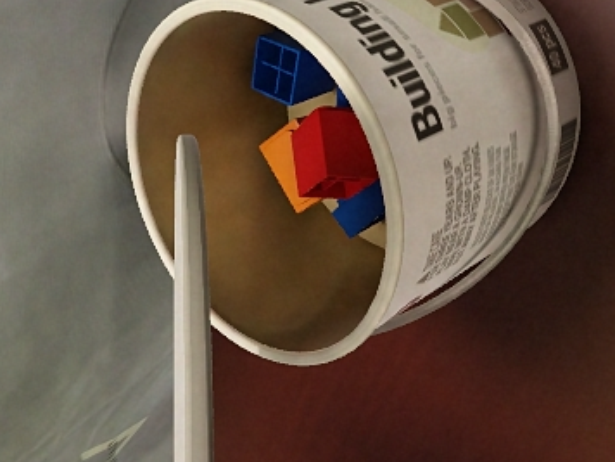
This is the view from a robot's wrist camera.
So is the white round disc @ (187, 333) further from the camera than 0.22 meters, would you say? Answer: no
So is pixel (379, 295) further from the camera than 0.5 meters, would you say? Answer: no
So is pixel (251, 417) further from the camera than 1.1 meters, would you say? Answer: no
So is pixel (199, 293) further from the camera than 0.25 meters, would you say? Answer: no
